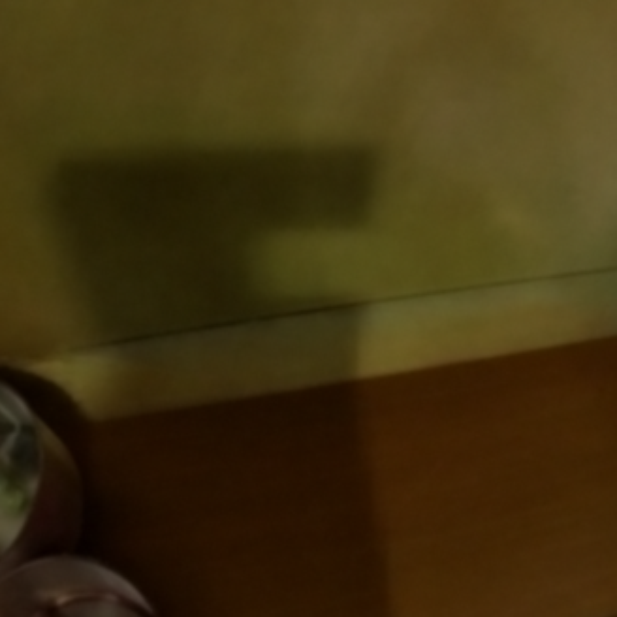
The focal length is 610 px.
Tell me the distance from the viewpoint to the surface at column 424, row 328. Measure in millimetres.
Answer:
245mm.
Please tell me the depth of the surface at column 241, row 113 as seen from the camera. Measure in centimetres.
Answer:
17.4cm.
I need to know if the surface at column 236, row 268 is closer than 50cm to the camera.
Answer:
Yes.
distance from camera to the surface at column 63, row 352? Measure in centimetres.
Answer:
22.0cm.
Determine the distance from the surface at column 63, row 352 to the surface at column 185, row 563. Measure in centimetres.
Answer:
9.1cm.
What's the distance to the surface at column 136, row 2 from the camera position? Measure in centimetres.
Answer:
14.6cm.
